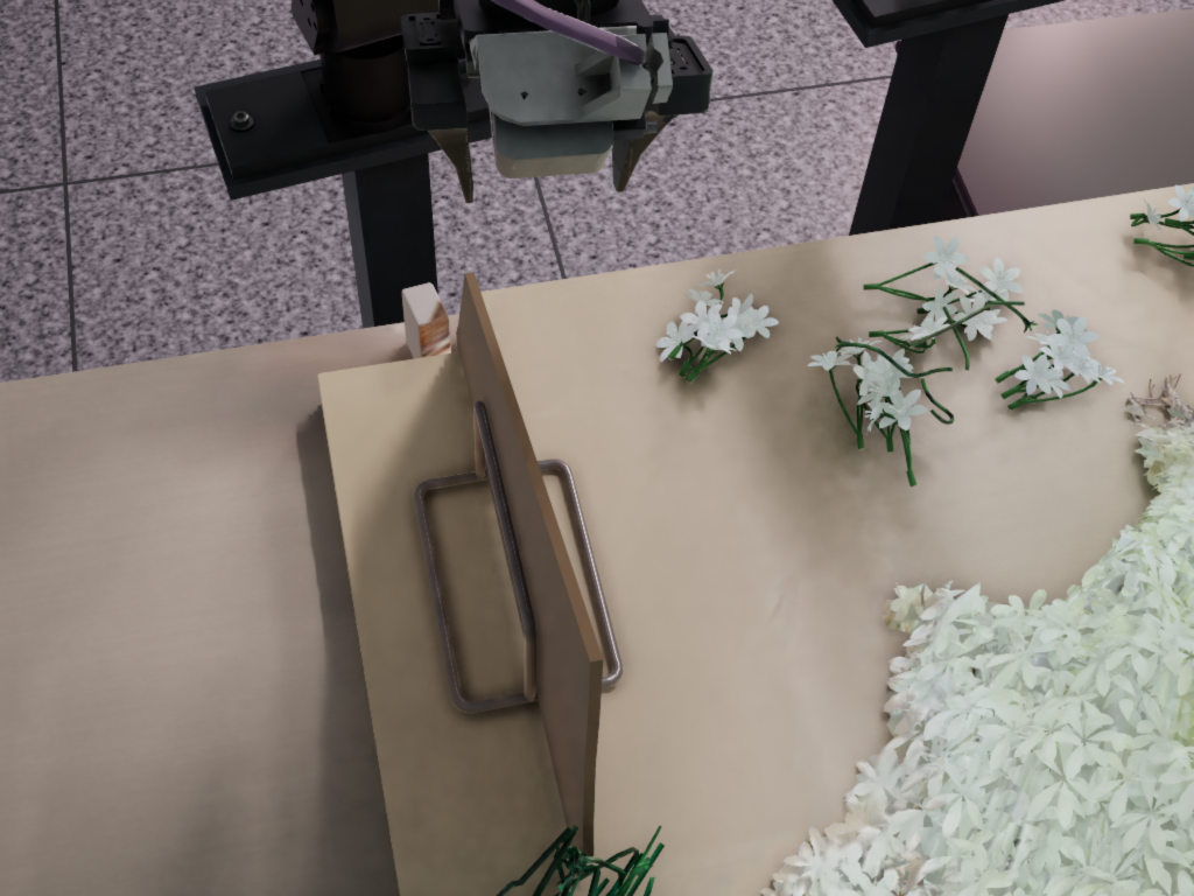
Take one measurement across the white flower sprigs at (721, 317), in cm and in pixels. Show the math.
Real size ≈ 6.6 cm
Edge pixels: (668, 358), (752, 295)
Size in the image = √((752 - 668)² + (358 - 295)²) = 105 px
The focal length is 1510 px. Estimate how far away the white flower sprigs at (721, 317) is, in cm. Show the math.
Depth = focal length × real size / size in the image = 1510 × 6.6 / 105 = 94.9 cm
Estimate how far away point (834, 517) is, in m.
0.86
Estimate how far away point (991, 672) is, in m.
0.80
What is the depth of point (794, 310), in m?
0.95
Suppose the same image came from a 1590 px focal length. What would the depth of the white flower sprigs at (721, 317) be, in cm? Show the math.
Depth = focal length × real size / size in the image = 1590 × 6.6 / 105 = 99.9 cm
